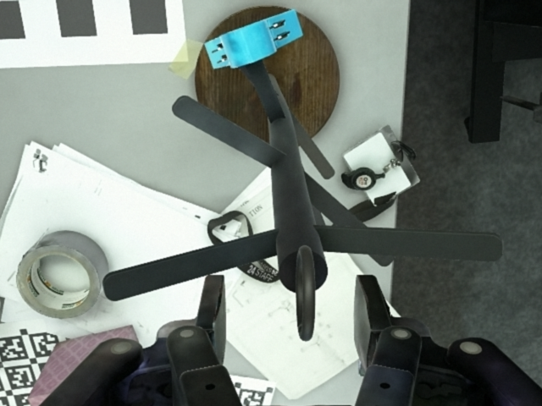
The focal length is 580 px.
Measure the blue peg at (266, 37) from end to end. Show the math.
True size ≈ 7.8 cm
Edge pixels: (209, 58), (300, 25)
Size in pixels = √((300 - 209)² + (58 - 25)²) = 97 px
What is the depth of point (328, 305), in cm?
81.5
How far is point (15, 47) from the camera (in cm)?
66.5
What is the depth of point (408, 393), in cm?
13.9
